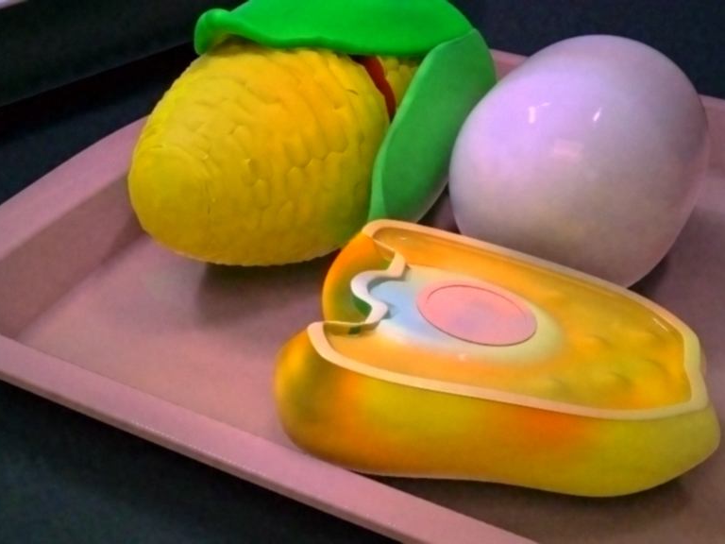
Q: Is the gap between the camera and the yellow toy bell pepper located at x=481, y=399 smaller than 40 centimeters?
[a] No
[b] Yes
A: [b] Yes
Q: Could you estimate how far the white toy egg located at x=598, y=109 is from the camera?
[a] 24.8 centimeters
[b] 15.2 centimeters
A: [a] 24.8 centimeters
Q: Please tell me the depth of the surface at x=549, y=427 as seen from the camera.
[a] 20.7 centimeters
[b] 12.2 centimeters
A: [a] 20.7 centimeters
Q: Can you tell me whether the surface at x=457, y=292 or the surface at x=448, y=75 is closer to the camera?
[a] the surface at x=448, y=75
[b] the surface at x=457, y=292
A: [b] the surface at x=457, y=292
